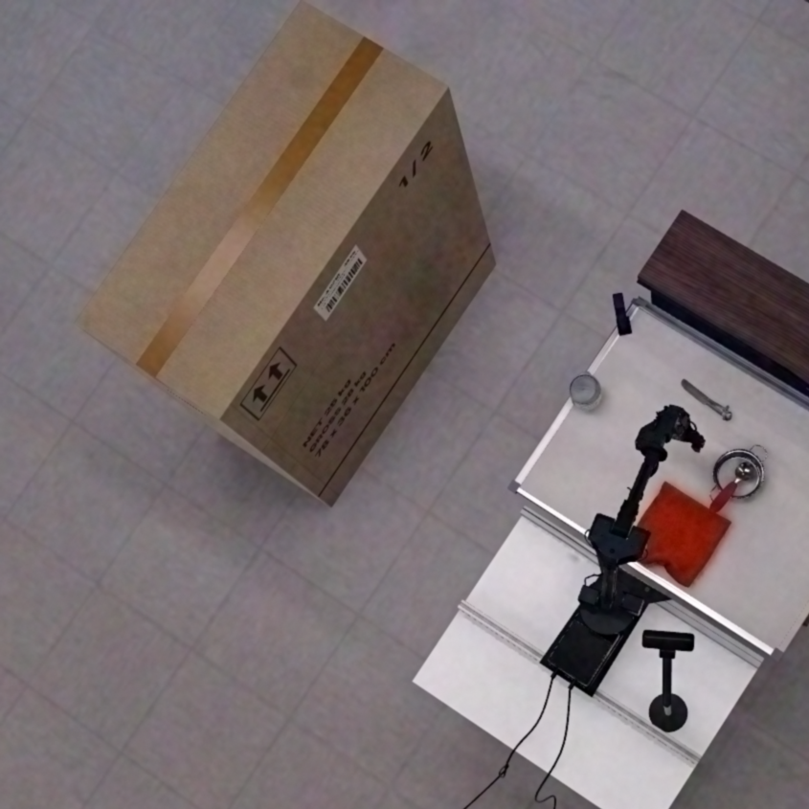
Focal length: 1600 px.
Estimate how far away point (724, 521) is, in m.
3.145
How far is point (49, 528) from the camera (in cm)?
408.9
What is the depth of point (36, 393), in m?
4.159
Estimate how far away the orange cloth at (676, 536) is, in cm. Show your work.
True span: about 15.7 cm
Edge pixels: (642, 515), (710, 557)
Span in pixels = sqrt((710 - 642)^2 + (557 - 515)^2) = 80 px
Distance = focal length * true span / span in pixels = 1600 * 15.7 / 80 = 314.0 cm
